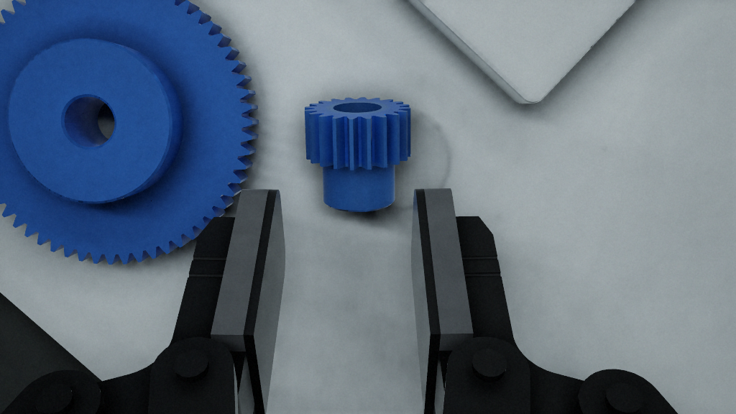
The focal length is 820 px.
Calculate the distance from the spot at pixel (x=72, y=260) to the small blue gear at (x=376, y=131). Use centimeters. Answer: 7.9
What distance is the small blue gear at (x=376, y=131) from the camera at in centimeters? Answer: 16.4
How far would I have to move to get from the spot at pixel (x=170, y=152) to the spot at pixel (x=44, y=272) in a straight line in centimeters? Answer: 4.8
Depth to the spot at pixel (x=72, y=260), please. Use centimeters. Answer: 18.9
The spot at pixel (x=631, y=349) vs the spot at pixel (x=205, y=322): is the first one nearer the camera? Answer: No
